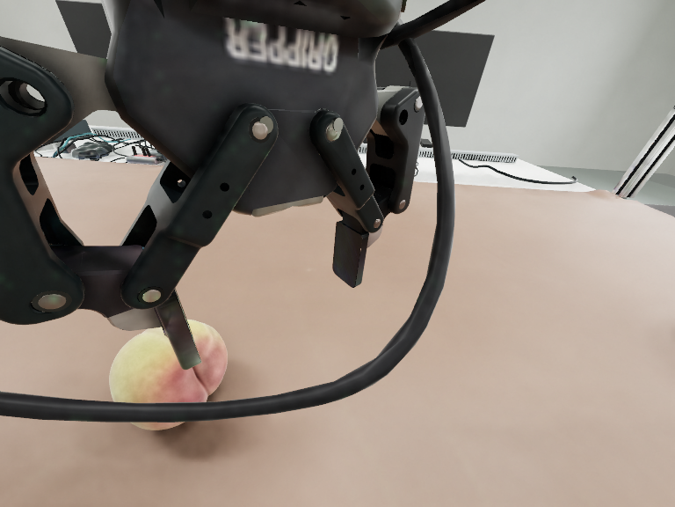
- Which of the spot at pixel [620, 341] and the spot at pixel [627, 178] is at the front, depth-wise? Use a full sentence.
- In the comparison between the spot at pixel [620, 341] and the spot at pixel [627, 178], the closer to the camera is the spot at pixel [620, 341].
- Checking: how far is the spot at pixel [461, 444] from my camera right now in centimeters? Use a full sentence.
- Measured from the camera, the spot at pixel [461, 444] is 20.3 cm away.
- Measure the straight-line distance from the spot at pixel [315, 81] to the spot at pixel [613, 357]. I need it in centimeters. Use a full sentence.
- A string stretched from the spot at pixel [315, 81] to the spot at pixel [613, 357] would measure 42.6 cm.
- Determine whether the spot at pixel [209, 141] is positioned at a distance of less than 12 cm from the camera. Reply YES or NO.
- YES
- Report the depth value at the spot at pixel [315, 81]. I need it in centimeters. Use a full sentence.
- From the lens, the spot at pixel [315, 81] is about 7.5 cm away.
- As seen in the photo, which lies farther from the camera: the spot at pixel [256, 224] or the spot at pixel [613, 357]? Use a full sentence.
- Between the spot at pixel [256, 224] and the spot at pixel [613, 357], the more distant from the lens is the spot at pixel [256, 224].
